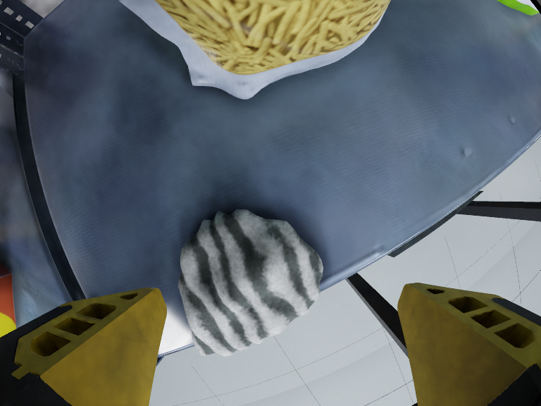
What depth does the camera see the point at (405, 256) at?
1360 mm
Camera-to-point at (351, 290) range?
1373 mm
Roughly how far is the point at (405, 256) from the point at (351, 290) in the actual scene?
376 mm
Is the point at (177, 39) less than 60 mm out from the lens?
no
